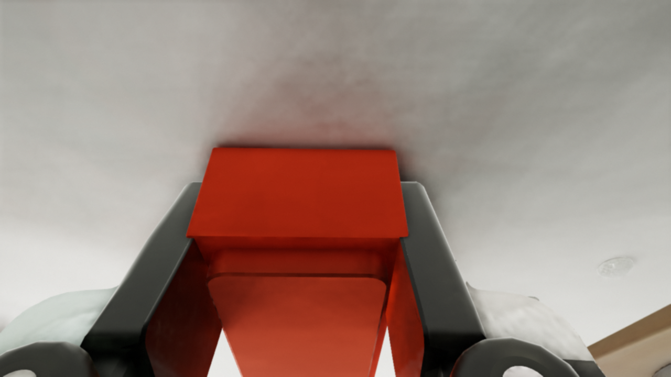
Straight-line distance, the red building block toy at <298, 213> to the spot at <655, 233>: 8cm.
Of the spot at <168, 250> and the spot at <618, 279>, the shallower in depth is the spot at <168, 250>.
The estimated depth of the red building block toy at <298, 213> from the camera is 6cm.
The distance of the spot at <498, 162> from the spot at <315, 199> is about 4cm.
Relative to the camera, the spot at <315, 199> sits at a depth of 6cm.
